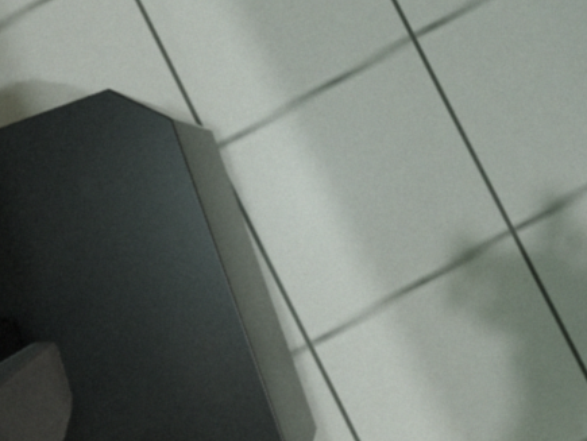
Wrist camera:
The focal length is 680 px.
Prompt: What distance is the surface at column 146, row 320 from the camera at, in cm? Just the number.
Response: 87.9

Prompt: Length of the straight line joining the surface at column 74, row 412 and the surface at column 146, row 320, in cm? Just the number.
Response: 14.2

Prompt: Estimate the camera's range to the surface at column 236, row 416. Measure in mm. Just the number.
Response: 871

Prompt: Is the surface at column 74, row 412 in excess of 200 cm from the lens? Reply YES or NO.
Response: NO

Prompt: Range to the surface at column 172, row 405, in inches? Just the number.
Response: 34.7

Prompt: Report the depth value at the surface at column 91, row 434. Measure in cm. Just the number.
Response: 89.5

